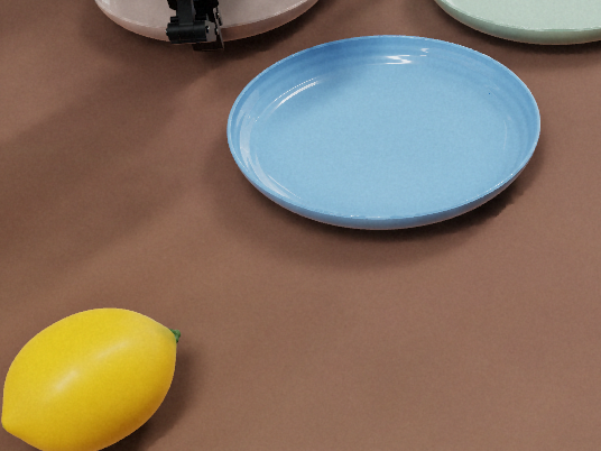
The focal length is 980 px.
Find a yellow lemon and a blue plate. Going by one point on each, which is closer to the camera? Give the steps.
Yellow lemon: at (130, 356), depth ≈ 44.5 cm
Blue plate: at (340, 112), depth ≈ 67.5 cm
Depths: 44.5 < 67.5
Answer: yellow lemon
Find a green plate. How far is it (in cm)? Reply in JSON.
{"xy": [547, 3], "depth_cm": 78.1}
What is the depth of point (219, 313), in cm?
54.0
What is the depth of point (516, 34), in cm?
71.7
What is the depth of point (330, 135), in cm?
65.5
